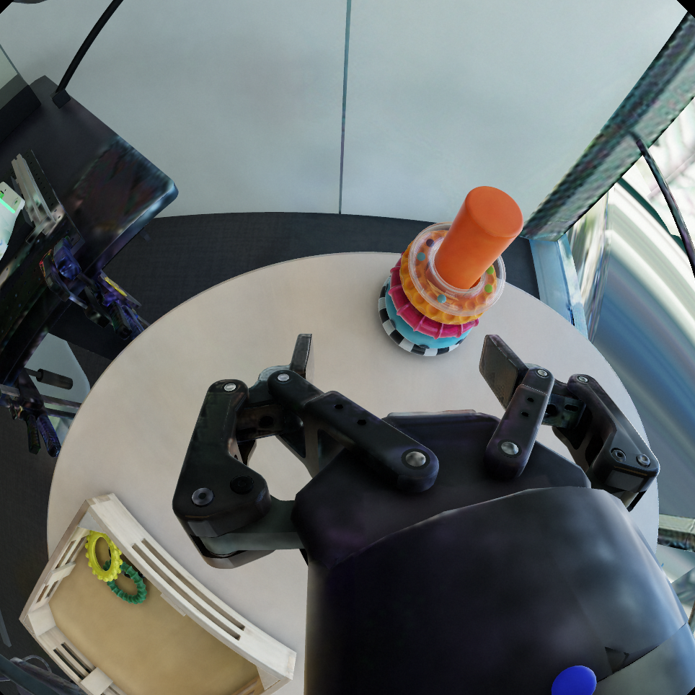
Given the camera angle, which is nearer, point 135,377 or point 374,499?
point 374,499

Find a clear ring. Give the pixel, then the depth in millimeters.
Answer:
(429,247), 247 millimeters

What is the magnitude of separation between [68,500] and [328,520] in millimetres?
443

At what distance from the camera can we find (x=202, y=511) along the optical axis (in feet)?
0.208

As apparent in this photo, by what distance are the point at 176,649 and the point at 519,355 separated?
557mm

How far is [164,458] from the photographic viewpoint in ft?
1.027

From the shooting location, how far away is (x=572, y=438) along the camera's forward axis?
0.114m

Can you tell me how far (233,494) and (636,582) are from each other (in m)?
0.079

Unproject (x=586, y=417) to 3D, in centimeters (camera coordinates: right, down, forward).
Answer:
(10.3, 2.9, 11.6)

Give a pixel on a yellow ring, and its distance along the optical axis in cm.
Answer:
[115,555], 25.2 cm

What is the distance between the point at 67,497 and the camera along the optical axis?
0.288 metres

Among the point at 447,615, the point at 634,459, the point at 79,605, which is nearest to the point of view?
the point at 447,615

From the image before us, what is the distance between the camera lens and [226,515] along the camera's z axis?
6.5 centimetres

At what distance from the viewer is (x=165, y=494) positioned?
0.303 meters

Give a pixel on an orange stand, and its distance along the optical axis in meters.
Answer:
(498, 219), 0.175 meters

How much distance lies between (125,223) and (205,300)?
18.0 cm

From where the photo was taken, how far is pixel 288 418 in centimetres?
11.8

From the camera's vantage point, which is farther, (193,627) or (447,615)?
(193,627)

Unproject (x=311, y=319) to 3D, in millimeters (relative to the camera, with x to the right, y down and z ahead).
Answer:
(-39, -31, 358)

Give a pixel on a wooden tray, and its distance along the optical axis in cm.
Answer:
(179,649), 24.8 cm

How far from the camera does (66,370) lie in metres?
0.915

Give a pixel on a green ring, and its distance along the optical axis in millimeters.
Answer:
(140, 595), 253 millimeters
